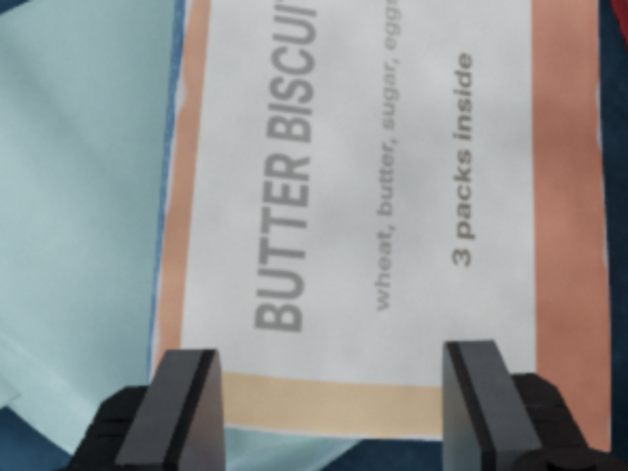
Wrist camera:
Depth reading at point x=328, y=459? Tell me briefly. Approximately 28.2 cm.
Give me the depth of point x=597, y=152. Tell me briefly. Roughly 24.1 cm from the viewpoint.
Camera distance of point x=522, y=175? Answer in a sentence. The depth is 23.5 cm.
